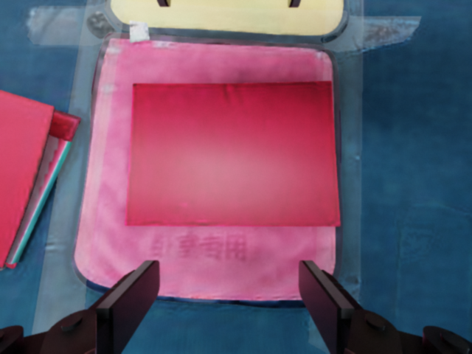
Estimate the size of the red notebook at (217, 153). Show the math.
Physical size ≈ 22.0 cm
Edges: (129, 153), (335, 153)
Size in the image = 335 - 129 = 206 px
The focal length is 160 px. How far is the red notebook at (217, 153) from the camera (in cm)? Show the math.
Depth = focal length * physical size / size in the image = 160 * 22.0 / 206 = 17.1 cm
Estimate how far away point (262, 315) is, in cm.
17.2
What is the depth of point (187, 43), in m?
0.20
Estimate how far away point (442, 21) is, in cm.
20.1
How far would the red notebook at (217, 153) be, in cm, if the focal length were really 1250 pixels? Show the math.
Depth = focal length * physical size / size in the image = 1250 * 22.0 / 206 = 133.5 cm
